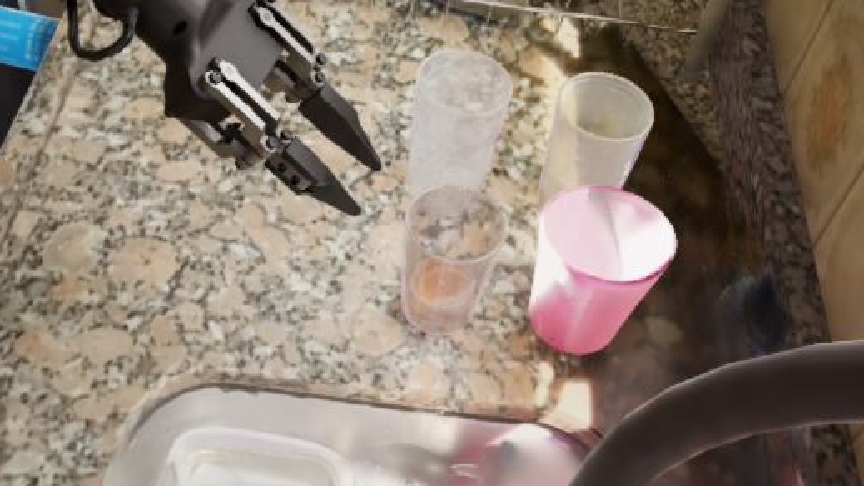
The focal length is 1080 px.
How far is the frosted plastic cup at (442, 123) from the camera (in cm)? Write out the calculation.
True span ~ 6.3 cm
Opposite edges: (411, 121), (501, 129)
Span in the image = sqrt((501 - 411)**2 + (129 - 121)**2) = 90 px
Distance from the camera = focal length * true span / span in the image = 1080 * 6.3 / 90 = 75.6 cm
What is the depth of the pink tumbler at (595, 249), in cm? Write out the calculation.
True span ~ 11.7 cm
Opposite edges: (534, 329), (637, 195)
Span in the image = sqrt((637 - 534)**2 + (329 - 195)**2) = 169 px
Distance from the camera = focal length * true span / span in the image = 1080 * 11.7 / 169 = 74.8 cm
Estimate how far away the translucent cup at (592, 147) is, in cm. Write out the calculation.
True span ~ 6.4 cm
Opposite edges: (549, 138), (637, 157)
Span in the image = sqrt((637 - 549)**2 + (157 - 138)**2) = 90 px
Distance from the camera = focal length * true span / span in the image = 1080 * 6.4 / 90 = 76.8 cm
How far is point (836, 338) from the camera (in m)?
0.690
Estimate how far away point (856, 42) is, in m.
0.722
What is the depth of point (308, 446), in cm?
76.1
